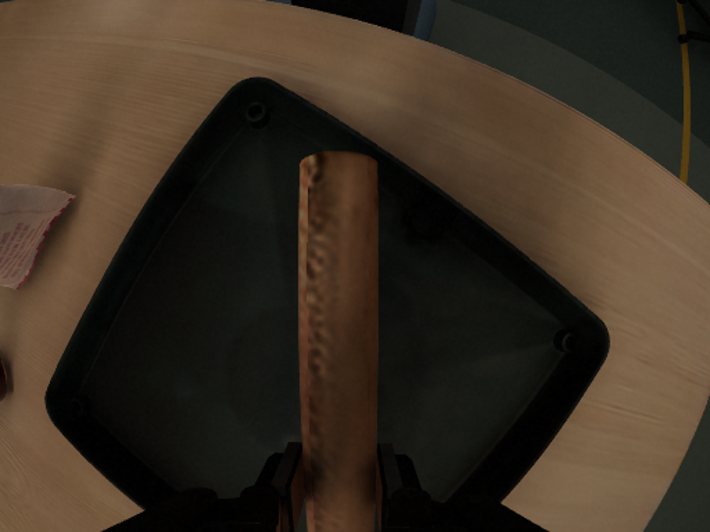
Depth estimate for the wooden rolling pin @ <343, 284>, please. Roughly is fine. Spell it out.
eleven centimetres
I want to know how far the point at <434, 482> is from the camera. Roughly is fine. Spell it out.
twenty-one centimetres
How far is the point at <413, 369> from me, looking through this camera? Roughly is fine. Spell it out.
twenty-one centimetres
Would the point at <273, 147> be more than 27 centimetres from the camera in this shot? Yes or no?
no
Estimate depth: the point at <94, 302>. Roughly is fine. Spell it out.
nineteen centimetres
